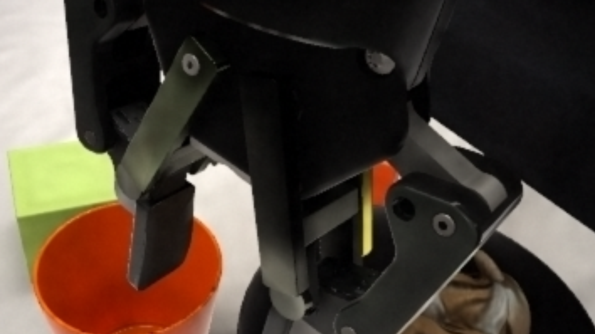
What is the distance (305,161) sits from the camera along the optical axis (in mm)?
173

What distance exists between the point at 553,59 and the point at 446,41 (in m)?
0.089

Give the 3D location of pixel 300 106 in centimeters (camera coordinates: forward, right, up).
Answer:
(16.8, 0.1, 1.4)

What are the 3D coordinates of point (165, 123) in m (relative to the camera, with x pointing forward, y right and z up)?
(0.193, -0.035, 0.012)

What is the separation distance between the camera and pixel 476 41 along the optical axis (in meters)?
0.562

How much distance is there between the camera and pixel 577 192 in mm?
541

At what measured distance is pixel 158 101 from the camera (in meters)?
0.193

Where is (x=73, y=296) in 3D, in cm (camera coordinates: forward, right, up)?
(34.5, -10.4, -6.0)

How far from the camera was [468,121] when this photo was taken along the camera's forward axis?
60.0 cm

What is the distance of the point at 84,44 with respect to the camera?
0.209 meters

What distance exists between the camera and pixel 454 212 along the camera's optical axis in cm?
14.8

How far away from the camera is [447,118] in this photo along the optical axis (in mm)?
619

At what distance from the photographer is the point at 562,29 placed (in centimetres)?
57.2
